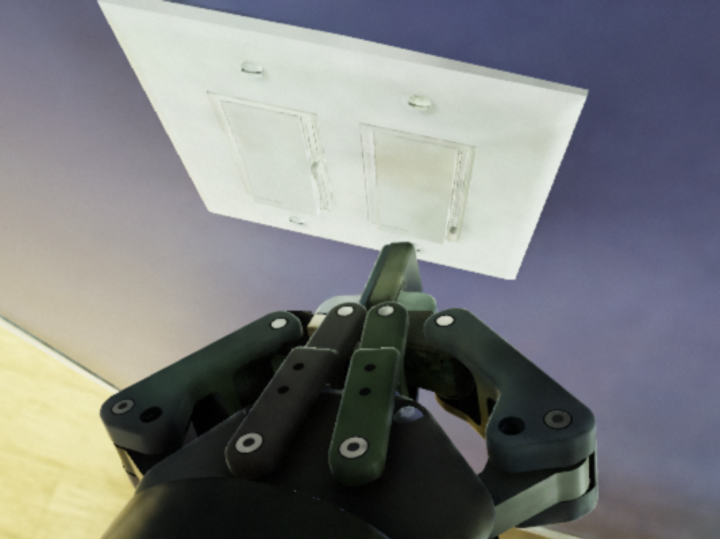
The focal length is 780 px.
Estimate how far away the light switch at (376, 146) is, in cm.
23.4
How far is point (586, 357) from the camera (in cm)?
37.8
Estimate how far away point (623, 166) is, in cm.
21.4
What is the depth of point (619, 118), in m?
0.194
